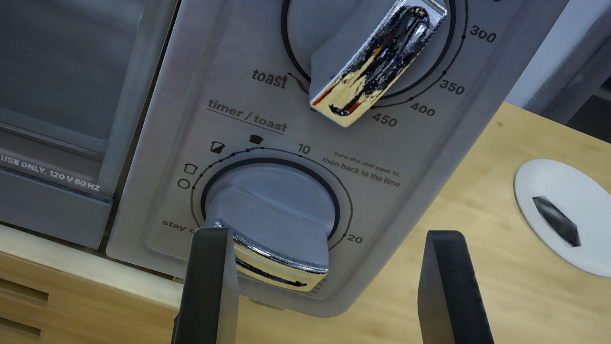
Query: Compared with the jaws, is the surface at (259,65) on the left or the right? Answer in JSON.
Result: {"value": "left"}
Query: How far must I translate sideways so my jaws align with the surface at (481,263)? Give it in millimetres. Answer in JSON. Positive means right.
Result: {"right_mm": 93}
